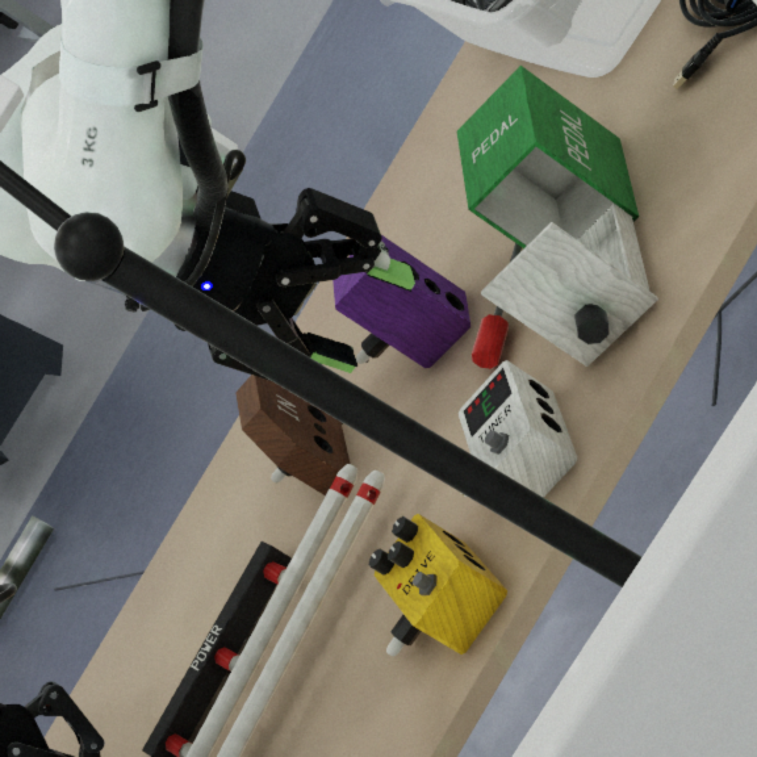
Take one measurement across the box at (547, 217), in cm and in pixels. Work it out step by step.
Physical size ~ 10.4 cm
Edges: (497, 229), (634, 197)
Apparent size = sqrt((634 - 497)**2 + (229 - 197)**2) = 141 px
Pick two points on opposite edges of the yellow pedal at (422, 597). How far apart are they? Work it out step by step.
Physical size ~ 9.3 cm
Edges: (386, 648), (463, 541)
Apparent size = sqrt((463 - 386)**2 + (648 - 541)**2) = 132 px
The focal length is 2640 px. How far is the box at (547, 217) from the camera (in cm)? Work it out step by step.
Depth = focal length * physical size / apparent size = 2640 * 10.4 / 141 = 194.7 cm
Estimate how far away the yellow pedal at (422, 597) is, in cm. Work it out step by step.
Depth = focal length * physical size / apparent size = 2640 * 9.3 / 132 = 186.0 cm
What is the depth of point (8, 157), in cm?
166.7
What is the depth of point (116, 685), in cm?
220.4
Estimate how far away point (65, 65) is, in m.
1.530
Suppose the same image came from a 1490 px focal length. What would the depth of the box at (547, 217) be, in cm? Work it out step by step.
Depth = focal length * physical size / apparent size = 1490 * 10.4 / 141 = 109.9 cm
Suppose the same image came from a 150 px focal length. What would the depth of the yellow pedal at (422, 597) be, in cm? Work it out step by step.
Depth = focal length * physical size / apparent size = 150 * 9.3 / 132 = 10.6 cm
